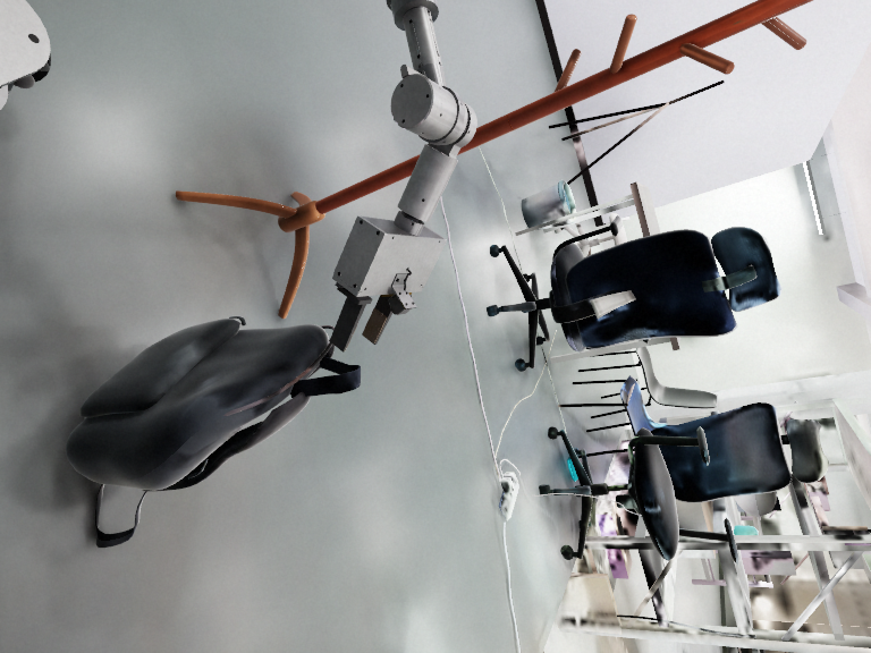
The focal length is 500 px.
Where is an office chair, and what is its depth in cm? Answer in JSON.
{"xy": [662, 293], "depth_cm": 213.8}
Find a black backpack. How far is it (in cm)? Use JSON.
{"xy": [154, 429], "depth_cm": 66.8}
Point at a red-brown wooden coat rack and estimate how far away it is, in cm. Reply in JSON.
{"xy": [641, 64], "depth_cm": 82.3}
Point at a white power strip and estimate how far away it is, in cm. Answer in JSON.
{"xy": [510, 477], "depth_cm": 219.4}
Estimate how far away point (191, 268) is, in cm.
113.7
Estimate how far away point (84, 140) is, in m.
0.996
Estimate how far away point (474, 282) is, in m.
2.429
